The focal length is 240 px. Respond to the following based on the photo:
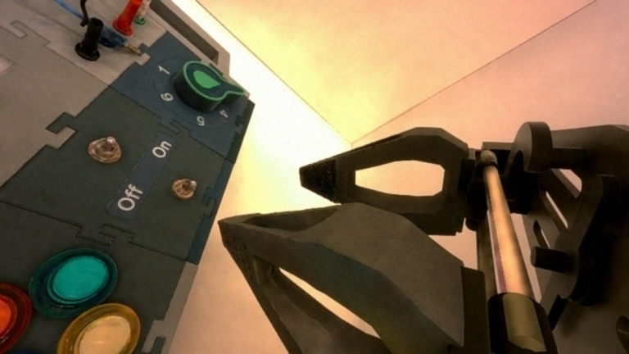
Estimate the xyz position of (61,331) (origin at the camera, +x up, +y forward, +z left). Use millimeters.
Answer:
(-76, 120, 124)

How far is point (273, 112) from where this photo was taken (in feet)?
1.575

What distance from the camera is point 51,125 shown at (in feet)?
0.483

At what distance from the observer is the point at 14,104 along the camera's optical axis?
13.8 centimetres

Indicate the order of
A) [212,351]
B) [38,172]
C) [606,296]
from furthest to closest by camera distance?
[212,351]
[38,172]
[606,296]

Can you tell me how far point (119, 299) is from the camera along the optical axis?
140 mm

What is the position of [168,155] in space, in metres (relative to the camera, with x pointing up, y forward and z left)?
(0.017, 0.195, 0.117)

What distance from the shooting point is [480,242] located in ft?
0.308

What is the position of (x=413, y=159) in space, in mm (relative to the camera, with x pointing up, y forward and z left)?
(8, 111, -45)

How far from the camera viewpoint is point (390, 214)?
5.3cm

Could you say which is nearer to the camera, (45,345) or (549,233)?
(549,233)

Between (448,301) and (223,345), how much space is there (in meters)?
0.289

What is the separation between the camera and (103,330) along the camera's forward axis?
124mm

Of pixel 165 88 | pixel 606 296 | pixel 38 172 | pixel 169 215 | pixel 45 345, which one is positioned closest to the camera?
pixel 606 296

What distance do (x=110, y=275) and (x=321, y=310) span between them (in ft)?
0.442

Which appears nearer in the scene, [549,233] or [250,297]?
[549,233]

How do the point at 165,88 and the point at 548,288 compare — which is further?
the point at 165,88

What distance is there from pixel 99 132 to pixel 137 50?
8.6 centimetres

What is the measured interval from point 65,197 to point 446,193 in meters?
0.205

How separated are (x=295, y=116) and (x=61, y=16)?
0.387 meters

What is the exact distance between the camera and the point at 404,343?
0.037 metres

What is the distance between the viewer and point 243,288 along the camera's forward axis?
0.960 feet

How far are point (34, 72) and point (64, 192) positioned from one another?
0.080 metres
